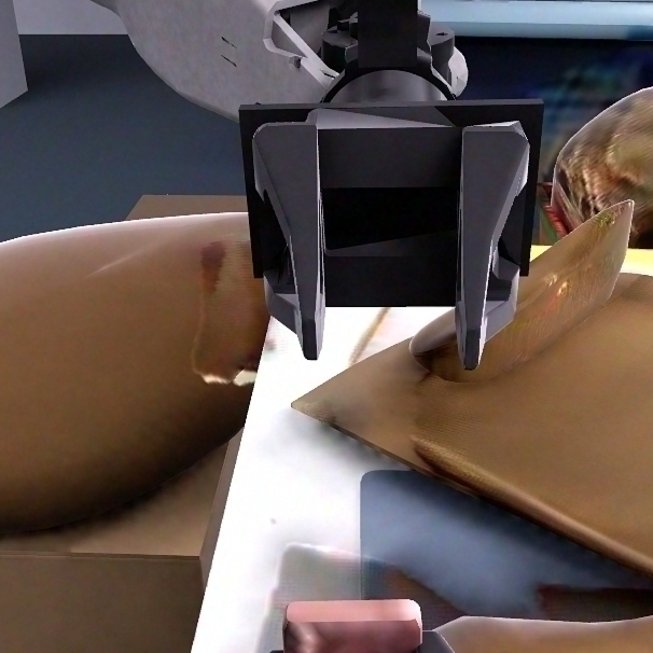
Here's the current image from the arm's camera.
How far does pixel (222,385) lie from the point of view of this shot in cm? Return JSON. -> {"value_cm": 101.1}
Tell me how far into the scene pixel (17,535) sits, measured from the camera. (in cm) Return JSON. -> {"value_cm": 94.9}
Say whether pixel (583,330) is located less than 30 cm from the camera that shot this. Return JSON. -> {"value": false}
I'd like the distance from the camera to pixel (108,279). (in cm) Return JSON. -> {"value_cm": 113.0}
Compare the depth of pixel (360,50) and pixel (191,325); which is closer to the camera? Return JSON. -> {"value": "pixel (360,50)"}
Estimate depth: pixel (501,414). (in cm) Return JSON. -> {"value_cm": 57.1}
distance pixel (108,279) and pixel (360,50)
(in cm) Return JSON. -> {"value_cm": 89.1}
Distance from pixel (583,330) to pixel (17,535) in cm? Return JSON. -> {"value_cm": 64.2}
